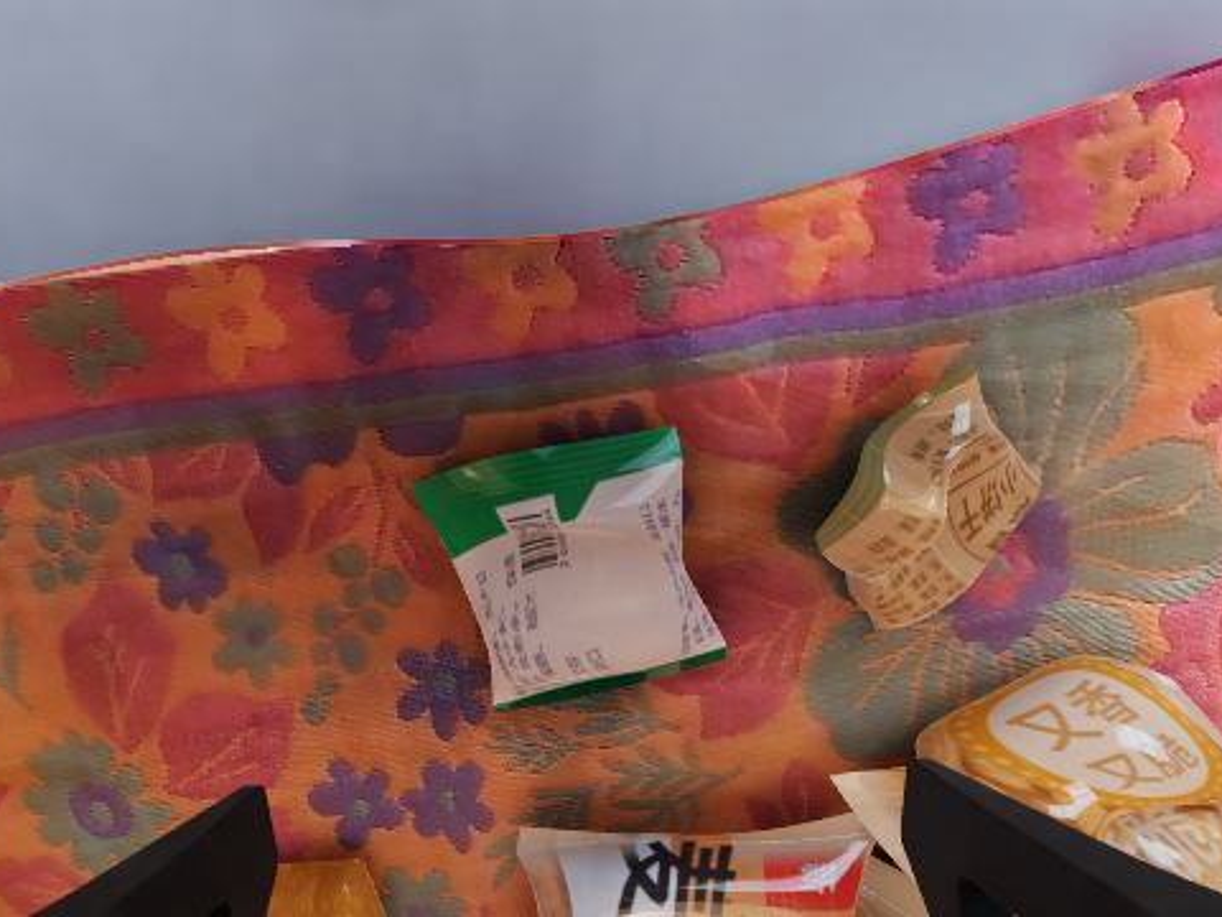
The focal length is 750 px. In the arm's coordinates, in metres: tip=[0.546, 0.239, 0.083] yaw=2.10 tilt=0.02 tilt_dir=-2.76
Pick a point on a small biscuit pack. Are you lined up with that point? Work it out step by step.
Small biscuit pack: at (943, 459)
Spot straight below the gripper: (567, 553)
Error right in the picture ≈ 0.088 m
Error up in the picture ≈ 0.022 m
Picture right, in the arm's axes = (cos(yaw), sin(yaw)) = (cos(2.10), sin(2.10)) = (-0.505, 0.863)
Picture up, in the arm's axes = (-sin(yaw), cos(yaw)) = (-0.863, -0.505)
Move = error right × picture right + error up × picture up = 0.088 × (-0.505, 0.863) + 0.022 × (-0.863, -0.505) = (-0.063, 0.065) m
Goal = tip + move = (0.546, 0.239) + (-0.063, 0.065) = (0.483, 0.304) m
Length of the move = √((-0.063)² + 0.065²) = 0.091 m
Lined up (within 0.02 m)? 0.091 ≥ 0.02, so no
